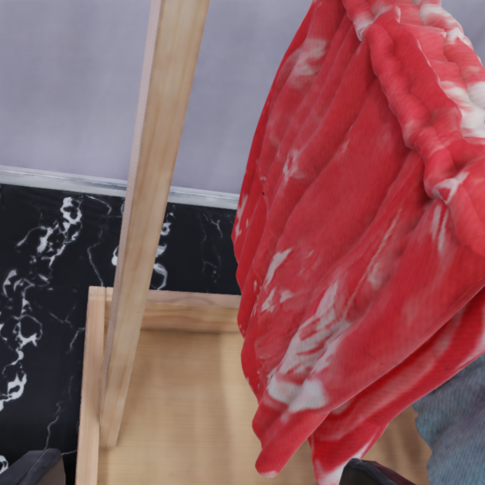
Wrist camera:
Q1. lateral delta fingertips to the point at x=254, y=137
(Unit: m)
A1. 0.059 right

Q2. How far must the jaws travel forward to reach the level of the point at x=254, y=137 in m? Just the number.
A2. 0.356

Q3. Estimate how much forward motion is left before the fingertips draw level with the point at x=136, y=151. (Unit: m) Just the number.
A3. 0.180

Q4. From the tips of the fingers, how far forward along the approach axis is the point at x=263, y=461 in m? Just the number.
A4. 0.146

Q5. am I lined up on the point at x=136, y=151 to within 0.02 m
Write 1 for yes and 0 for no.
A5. 0

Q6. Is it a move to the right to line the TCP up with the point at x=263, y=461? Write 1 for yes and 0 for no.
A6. 1

